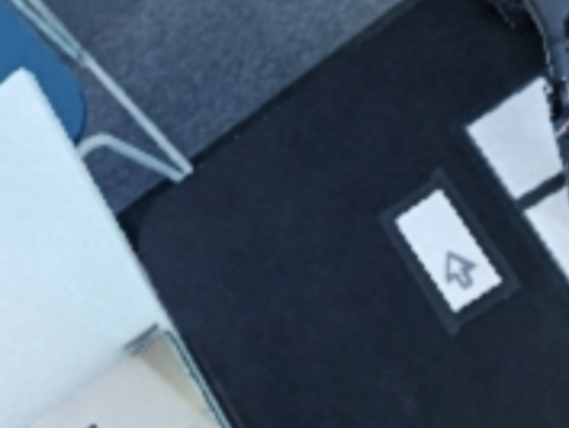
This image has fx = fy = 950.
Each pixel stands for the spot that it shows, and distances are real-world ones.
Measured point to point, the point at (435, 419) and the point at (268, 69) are 108.8 centimeters apart.
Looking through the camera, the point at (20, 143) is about 111.7 centimeters away.
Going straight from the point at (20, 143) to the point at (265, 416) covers 43.6 centimeters.
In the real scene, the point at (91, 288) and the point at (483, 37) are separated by 49.2 centimeters, point to point.
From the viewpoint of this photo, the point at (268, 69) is 187.5 centimeters away.
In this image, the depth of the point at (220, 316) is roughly 100.5 centimeters.
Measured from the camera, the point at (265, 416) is 96.5 centimeters away.
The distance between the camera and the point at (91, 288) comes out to 104.7 centimeters.
